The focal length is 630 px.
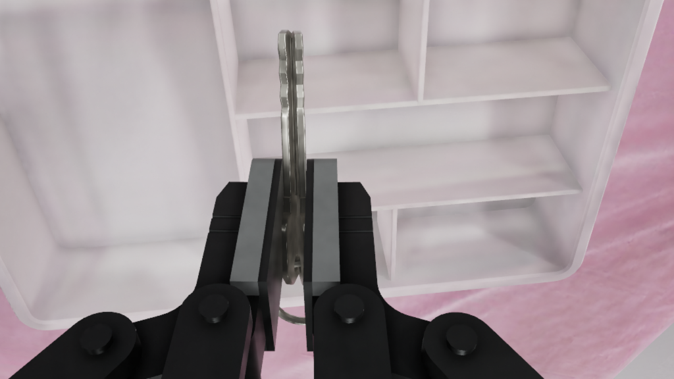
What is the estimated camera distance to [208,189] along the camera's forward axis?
0.835ft

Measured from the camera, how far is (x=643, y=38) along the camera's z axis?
18.4cm

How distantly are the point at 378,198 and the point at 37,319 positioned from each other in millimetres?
136

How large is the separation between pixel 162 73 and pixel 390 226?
0.10 meters

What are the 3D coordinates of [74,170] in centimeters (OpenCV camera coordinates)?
(-10.1, -0.7, 24.2)

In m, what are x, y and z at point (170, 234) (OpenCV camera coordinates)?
(-0.071, 0.019, 0.268)

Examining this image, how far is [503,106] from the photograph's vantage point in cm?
24.3

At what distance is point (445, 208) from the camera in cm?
27.4

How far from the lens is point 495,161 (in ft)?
0.79

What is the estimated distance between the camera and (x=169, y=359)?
0.326 feet

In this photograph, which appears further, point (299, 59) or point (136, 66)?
point (136, 66)

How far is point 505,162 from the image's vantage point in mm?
239

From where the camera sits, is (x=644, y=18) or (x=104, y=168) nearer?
(x=644, y=18)

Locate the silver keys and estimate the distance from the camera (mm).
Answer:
(292, 151), 140 mm

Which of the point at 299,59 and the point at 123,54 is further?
the point at 123,54

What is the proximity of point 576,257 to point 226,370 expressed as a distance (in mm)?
181

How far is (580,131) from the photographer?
0.739 ft

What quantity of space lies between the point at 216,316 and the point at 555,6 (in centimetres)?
17.1
